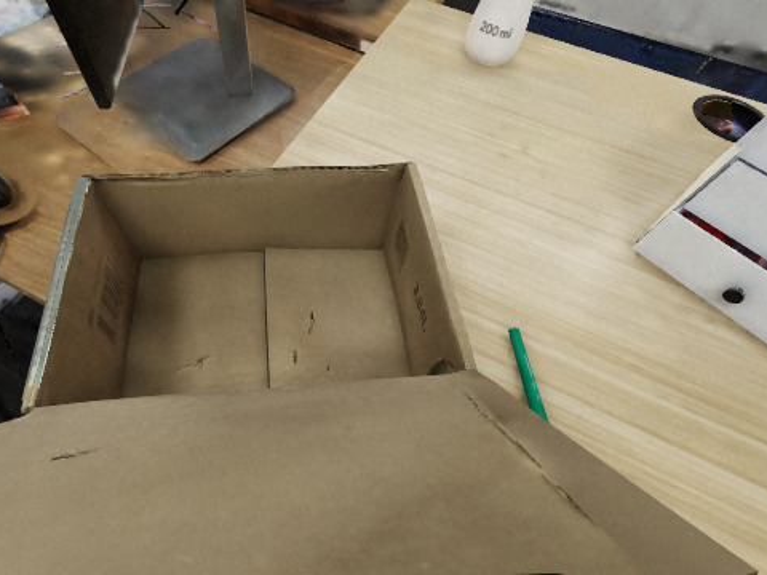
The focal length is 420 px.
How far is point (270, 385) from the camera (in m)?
0.312
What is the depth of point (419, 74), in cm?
54.2
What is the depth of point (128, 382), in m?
0.316
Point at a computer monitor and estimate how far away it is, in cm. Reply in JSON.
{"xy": [178, 88], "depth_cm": 62.8}
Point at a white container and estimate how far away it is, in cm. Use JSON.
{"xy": [486, 40], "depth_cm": 53.0}
